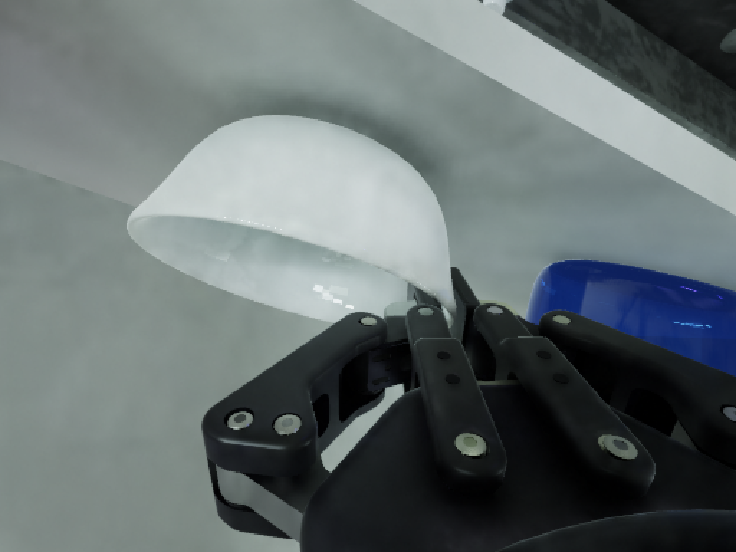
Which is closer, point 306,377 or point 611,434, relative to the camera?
point 611,434

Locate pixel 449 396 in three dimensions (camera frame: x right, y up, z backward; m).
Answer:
(0.016, -0.024, -0.083)

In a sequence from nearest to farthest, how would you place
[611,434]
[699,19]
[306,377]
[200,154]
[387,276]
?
[611,434] → [306,377] → [200,154] → [387,276] → [699,19]

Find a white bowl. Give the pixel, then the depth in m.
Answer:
[283,224], 0.098 m

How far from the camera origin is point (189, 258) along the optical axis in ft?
0.57

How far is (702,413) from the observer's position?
0.287 ft

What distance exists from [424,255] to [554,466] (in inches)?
2.44

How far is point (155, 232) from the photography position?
0.485 feet

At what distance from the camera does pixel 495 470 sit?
0.07 m

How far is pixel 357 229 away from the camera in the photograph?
10.5 centimetres

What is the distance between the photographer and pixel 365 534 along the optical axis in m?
0.06

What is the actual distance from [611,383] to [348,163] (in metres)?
0.10

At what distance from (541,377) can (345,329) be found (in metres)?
0.05

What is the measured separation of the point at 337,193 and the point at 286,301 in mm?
111

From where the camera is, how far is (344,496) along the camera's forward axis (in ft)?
0.23

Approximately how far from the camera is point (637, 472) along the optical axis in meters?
0.07

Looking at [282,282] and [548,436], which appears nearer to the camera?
[548,436]

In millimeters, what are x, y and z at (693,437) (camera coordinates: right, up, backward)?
(71, -35, -89)
